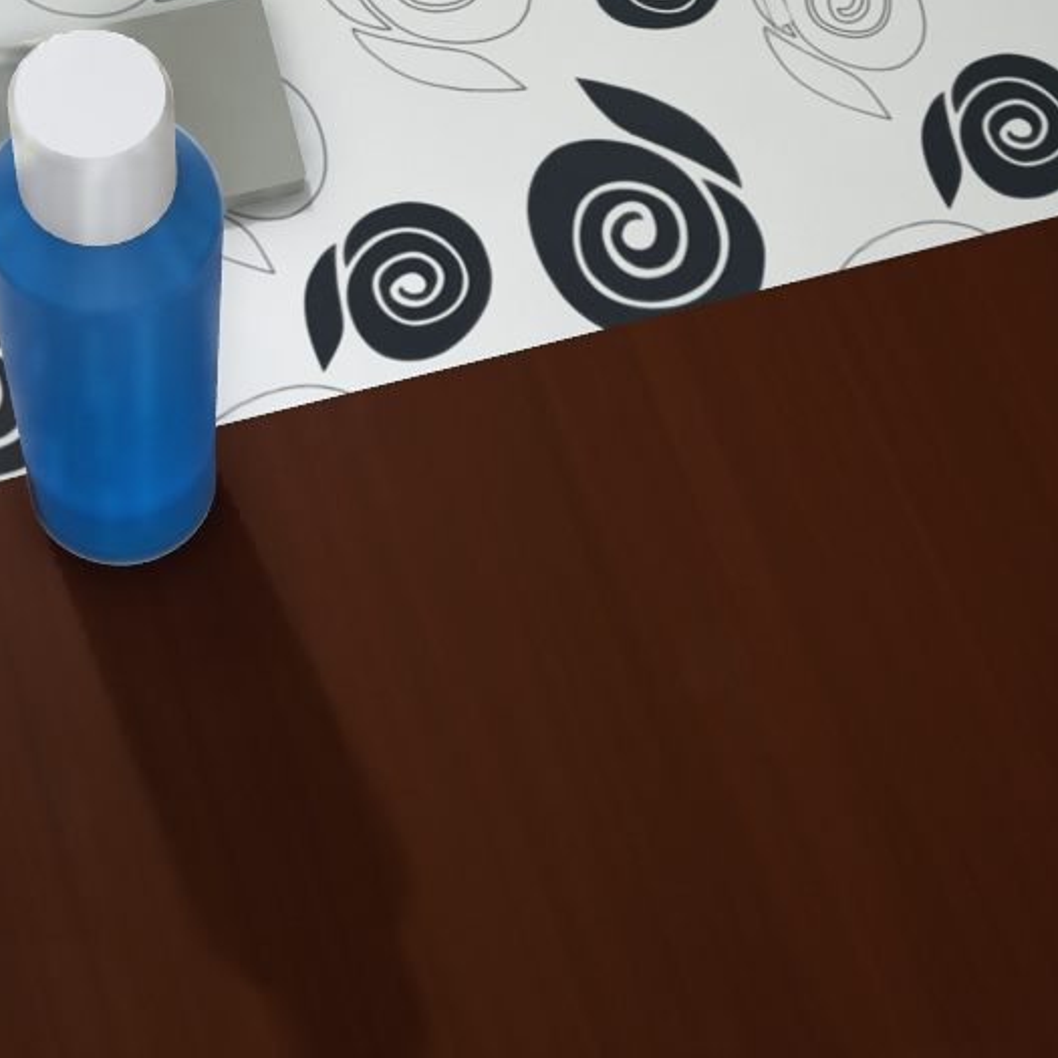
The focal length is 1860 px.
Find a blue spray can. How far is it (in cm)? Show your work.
Pixel: (134, 432)
Edges: (2, 352), (219, 341)
Apparent span = sqrt((219 - 2)^2 + (352 - 341)^2) = 217 px
Physical span ≈ 4.9 cm
Distance = focal length * physical span / apparent span = 1860 * 4.9 / 217 = 42.0 cm
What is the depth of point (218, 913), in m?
0.482
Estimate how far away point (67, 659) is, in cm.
50.5
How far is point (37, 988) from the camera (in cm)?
47.2
